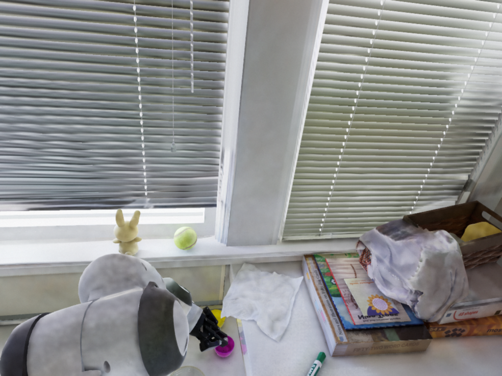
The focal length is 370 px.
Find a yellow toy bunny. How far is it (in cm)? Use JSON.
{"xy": [126, 230], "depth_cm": 92.2}
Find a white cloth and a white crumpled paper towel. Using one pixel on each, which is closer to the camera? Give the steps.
White cloth: at (418, 261), depth ≈ 85.4 cm
White crumpled paper towel: at (255, 293), depth ≈ 98.8 cm
Comparison: 85.4 < 98.8
Closer to the camera: white cloth
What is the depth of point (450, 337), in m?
0.952
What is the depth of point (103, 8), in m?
0.687
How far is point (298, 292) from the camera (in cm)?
102.7
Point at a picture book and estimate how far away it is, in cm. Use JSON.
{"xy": [346, 316], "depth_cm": 90.0}
